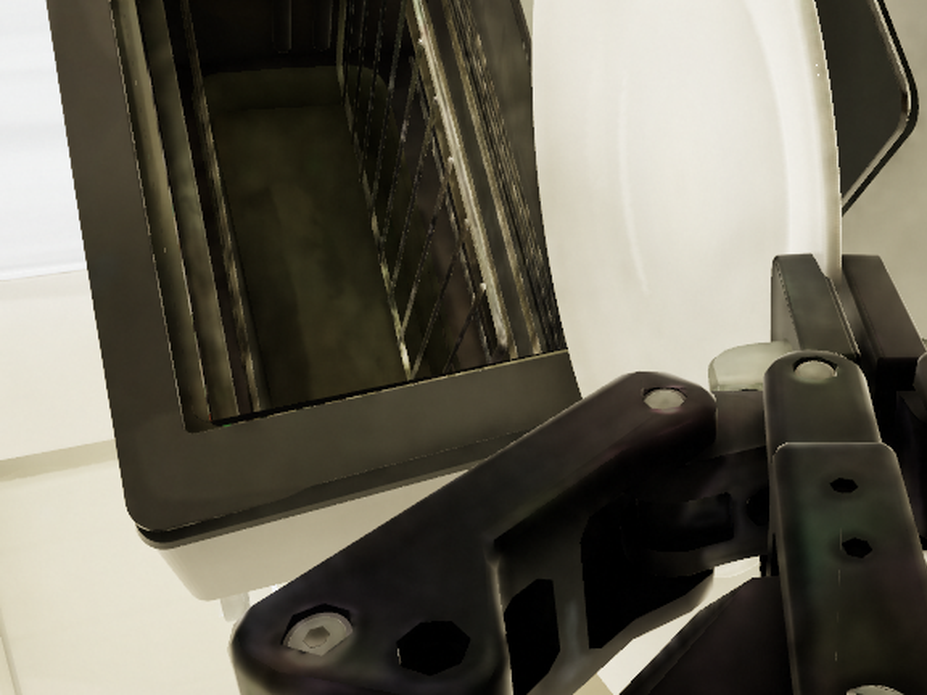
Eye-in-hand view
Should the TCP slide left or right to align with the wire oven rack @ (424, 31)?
Left.
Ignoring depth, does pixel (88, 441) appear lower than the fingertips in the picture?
Yes.
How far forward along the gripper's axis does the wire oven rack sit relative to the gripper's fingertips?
23.1 cm.
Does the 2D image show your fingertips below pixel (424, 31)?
Yes.
